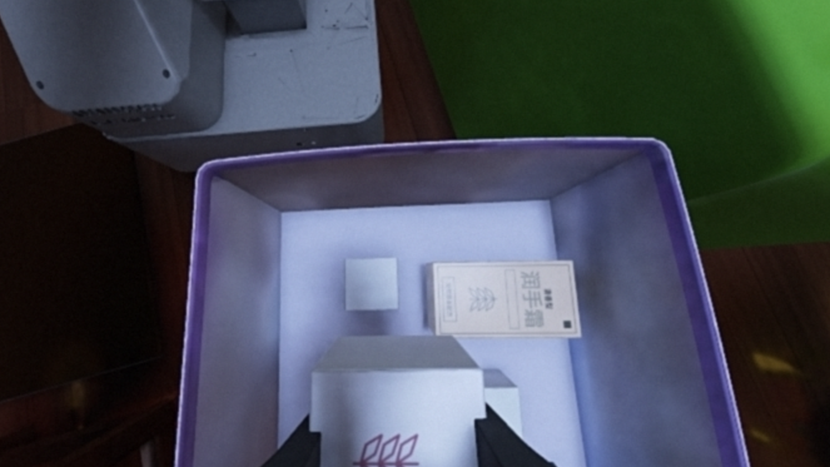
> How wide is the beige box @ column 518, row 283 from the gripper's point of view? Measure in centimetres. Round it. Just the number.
5
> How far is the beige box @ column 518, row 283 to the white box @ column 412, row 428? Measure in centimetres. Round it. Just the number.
18
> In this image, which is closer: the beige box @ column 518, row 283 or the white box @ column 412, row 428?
white box
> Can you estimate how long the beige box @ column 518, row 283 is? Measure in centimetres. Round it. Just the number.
10
